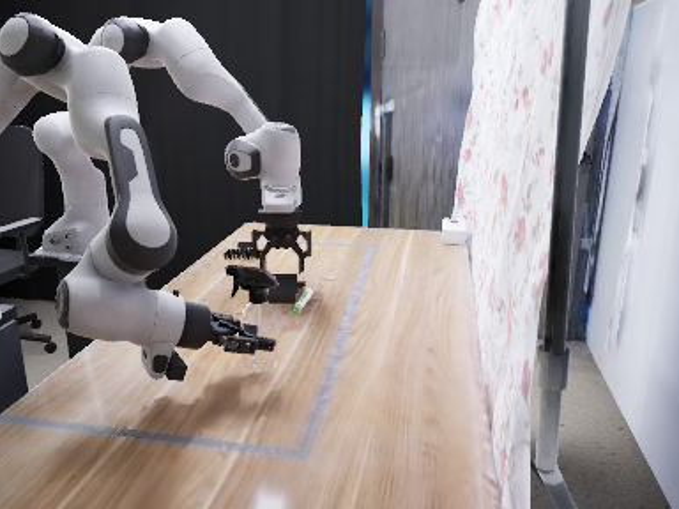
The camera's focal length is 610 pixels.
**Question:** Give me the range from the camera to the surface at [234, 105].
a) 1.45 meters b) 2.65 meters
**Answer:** a)

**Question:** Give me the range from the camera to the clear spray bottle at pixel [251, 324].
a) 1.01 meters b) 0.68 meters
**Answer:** a)

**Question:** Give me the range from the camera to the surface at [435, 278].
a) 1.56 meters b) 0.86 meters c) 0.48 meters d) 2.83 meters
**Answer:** a)

